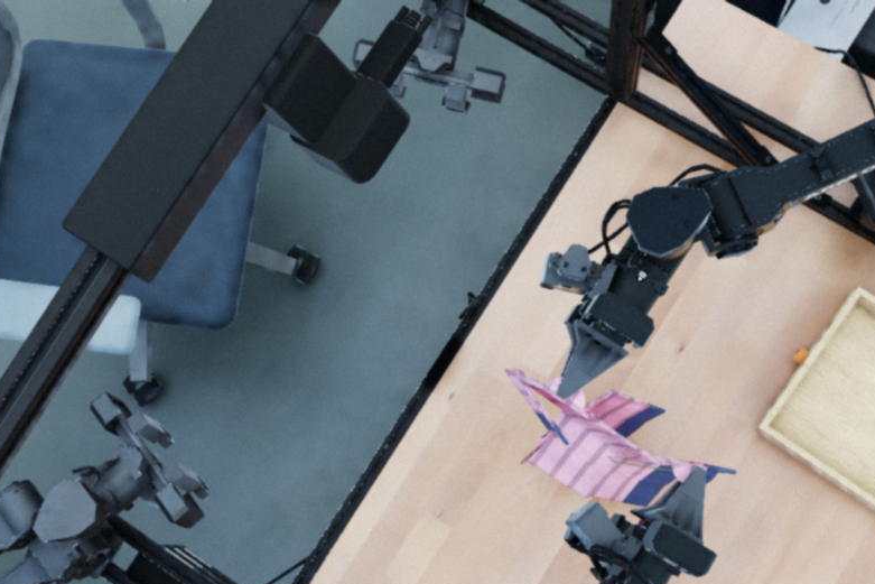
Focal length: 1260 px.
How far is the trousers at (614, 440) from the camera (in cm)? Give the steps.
True size ≈ 13.4 cm
Opposite edges: (602, 498), (625, 395)
Size in pixels = √((625 - 602)² + (498 - 395)²) = 106 px
Distance from the camera = focal length · true size / size in pixels = 1260 · 13.4 / 106 = 159.3 cm
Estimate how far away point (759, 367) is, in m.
1.606
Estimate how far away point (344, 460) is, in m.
2.598
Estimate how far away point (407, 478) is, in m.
1.650
